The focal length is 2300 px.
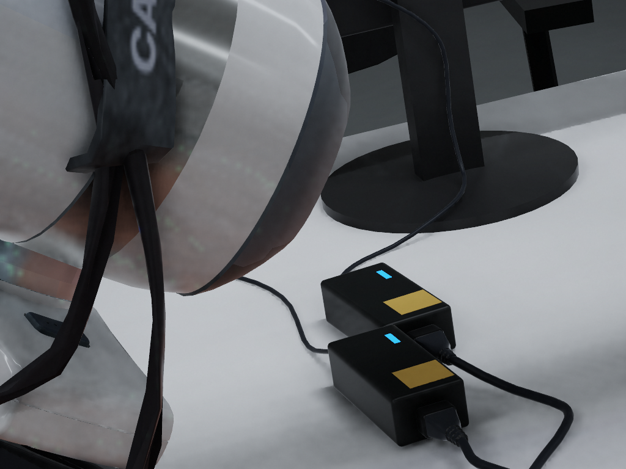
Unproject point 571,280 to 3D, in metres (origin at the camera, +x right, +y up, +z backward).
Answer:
(0.175, -0.031, -1.557)

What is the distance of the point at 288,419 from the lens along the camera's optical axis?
4.656 ft

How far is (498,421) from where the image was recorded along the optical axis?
1.372 meters

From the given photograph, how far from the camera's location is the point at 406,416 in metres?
1.350

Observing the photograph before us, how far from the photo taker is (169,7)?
54.9cm

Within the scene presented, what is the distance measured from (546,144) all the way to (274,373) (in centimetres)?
40.7

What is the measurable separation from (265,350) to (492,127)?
0.435m

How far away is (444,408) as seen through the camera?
1.345 m

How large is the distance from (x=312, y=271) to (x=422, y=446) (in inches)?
12.35

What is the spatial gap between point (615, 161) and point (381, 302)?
1.145 ft

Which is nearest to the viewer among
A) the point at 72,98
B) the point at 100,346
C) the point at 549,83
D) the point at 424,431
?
the point at 72,98

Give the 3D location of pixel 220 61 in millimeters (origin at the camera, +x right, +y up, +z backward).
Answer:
(-22, 42, -555)

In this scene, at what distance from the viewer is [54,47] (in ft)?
1.754

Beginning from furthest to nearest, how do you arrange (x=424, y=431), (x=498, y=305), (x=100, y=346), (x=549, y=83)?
1. (x=549, y=83)
2. (x=498, y=305)
3. (x=424, y=431)
4. (x=100, y=346)

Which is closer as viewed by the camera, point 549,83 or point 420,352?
point 420,352

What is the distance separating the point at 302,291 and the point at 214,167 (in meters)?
1.056

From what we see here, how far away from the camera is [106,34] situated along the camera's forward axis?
21.18 inches

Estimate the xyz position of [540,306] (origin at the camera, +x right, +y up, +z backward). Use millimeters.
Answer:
(151, -48, -1523)

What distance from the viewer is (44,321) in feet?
2.070

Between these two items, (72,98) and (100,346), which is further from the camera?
(100,346)

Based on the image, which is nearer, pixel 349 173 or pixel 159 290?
pixel 159 290

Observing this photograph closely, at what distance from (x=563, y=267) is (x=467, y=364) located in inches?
7.50

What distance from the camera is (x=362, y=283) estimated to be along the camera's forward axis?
1.523 meters
